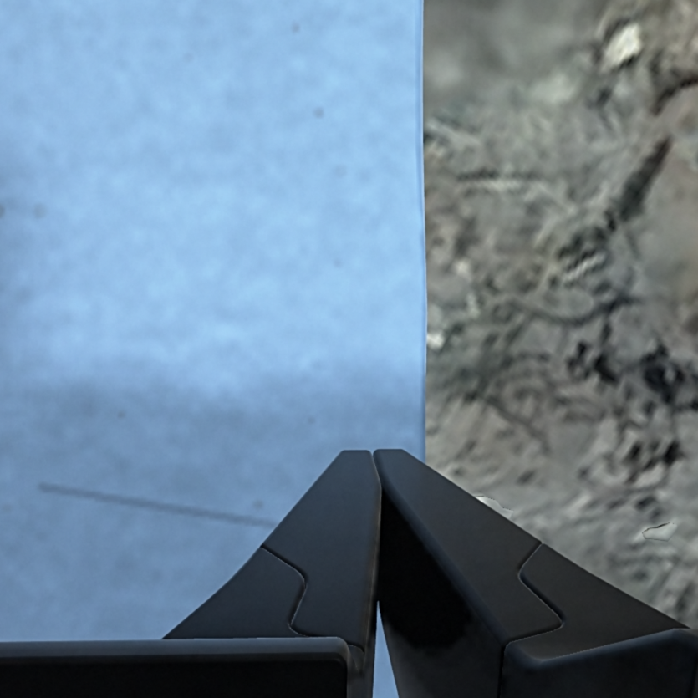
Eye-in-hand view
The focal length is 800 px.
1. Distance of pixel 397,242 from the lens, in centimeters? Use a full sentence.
Looking through the camera, pixel 397,242 is about 15.4 centimeters away.
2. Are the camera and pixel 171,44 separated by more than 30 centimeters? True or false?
false
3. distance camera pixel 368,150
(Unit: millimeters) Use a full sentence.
In camera coordinates, pixel 368,150 has a depth of 153 millimeters.
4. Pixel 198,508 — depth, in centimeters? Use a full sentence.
The distance from the camera to pixel 198,508 is 15.5 centimeters.
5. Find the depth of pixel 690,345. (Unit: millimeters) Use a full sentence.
The depth of pixel 690,345 is 370 millimeters.
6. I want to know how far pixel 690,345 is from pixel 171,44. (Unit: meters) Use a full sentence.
The straight-line distance between pixel 690,345 and pixel 171,44 is 0.296 meters.
